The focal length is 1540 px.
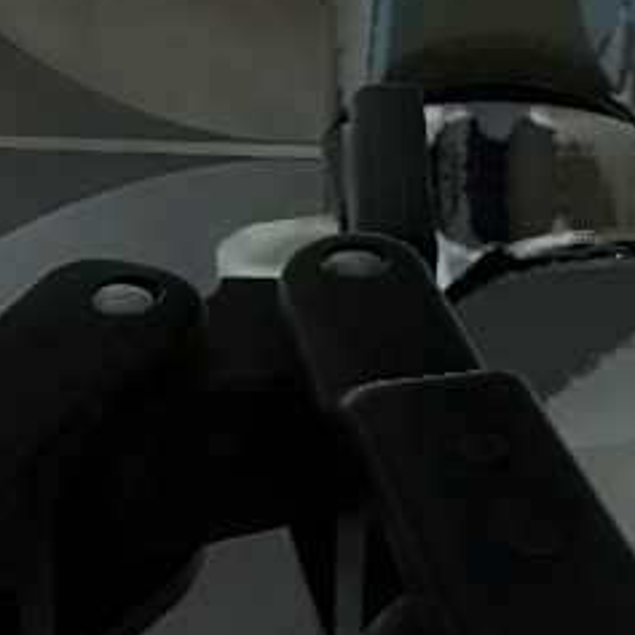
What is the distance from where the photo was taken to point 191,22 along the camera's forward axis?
1.055 ft

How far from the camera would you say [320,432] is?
0.399 ft

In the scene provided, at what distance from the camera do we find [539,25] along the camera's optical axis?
8.00 inches

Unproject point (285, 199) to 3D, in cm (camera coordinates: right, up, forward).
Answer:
(-0.6, 2.3, 30.0)

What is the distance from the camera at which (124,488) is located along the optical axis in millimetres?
119

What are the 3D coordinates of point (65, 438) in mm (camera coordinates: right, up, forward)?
(-17, -8, 105)

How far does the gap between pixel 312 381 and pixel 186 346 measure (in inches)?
0.40

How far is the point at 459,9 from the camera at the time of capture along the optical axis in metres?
0.20

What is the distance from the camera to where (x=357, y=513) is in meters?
0.10

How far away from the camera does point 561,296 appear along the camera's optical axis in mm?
139

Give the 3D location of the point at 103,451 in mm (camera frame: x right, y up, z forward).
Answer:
(-16, -10, 117)

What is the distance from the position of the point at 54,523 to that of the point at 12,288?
17.0 cm

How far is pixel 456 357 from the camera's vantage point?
11.0 cm

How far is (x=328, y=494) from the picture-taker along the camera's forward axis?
0.415ft
